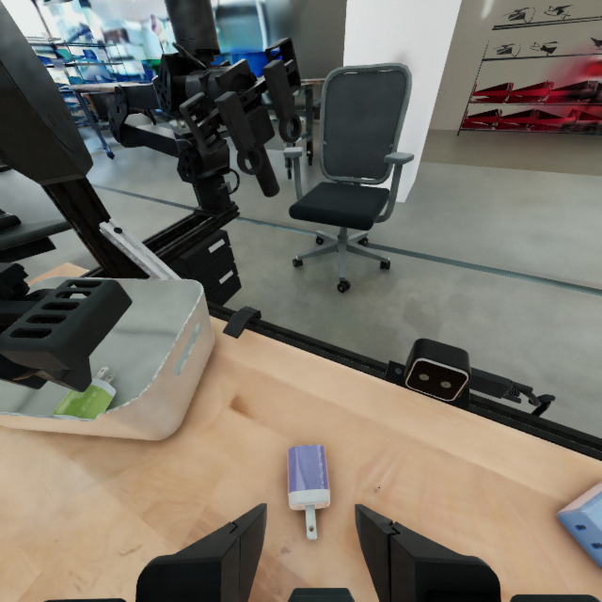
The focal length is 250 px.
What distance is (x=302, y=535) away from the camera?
174mm

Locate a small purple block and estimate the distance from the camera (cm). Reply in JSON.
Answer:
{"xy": [312, 459], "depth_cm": 18.1}

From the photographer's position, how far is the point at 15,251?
475mm

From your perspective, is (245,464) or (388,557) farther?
(245,464)

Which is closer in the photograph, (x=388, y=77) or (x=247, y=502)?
(x=247, y=502)

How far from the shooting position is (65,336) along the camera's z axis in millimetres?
123

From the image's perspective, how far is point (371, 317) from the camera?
4.733 ft

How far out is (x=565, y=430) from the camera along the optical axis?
0.21 m

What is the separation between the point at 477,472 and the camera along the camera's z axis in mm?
196

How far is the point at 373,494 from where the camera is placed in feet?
0.62

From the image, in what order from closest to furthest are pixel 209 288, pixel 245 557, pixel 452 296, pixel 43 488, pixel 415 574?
pixel 415 574
pixel 245 557
pixel 43 488
pixel 209 288
pixel 452 296

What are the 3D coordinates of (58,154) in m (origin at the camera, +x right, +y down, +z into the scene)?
(-0.109, -0.066, 0.112)

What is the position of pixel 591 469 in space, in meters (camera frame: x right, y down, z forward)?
(0.228, 0.133, 0.195)

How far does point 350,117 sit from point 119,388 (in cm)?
172.2

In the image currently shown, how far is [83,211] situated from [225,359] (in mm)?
251

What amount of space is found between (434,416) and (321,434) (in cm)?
10.6

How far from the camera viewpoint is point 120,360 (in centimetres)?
28.4

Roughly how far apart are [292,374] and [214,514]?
0.414ft

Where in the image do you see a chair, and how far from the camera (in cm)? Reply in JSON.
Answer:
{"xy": [375, 120], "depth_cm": 139.4}
